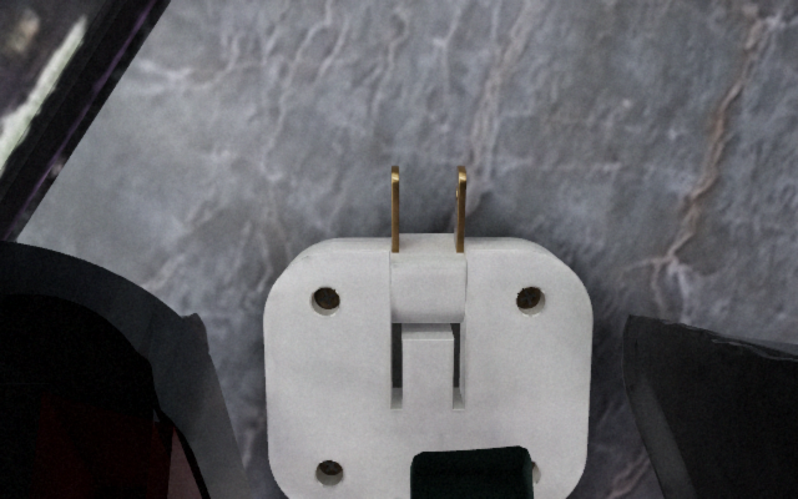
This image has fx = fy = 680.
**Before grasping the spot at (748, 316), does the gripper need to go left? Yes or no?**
no

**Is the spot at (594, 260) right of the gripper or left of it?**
right

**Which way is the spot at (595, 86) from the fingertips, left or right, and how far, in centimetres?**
right 3.8 centimeters

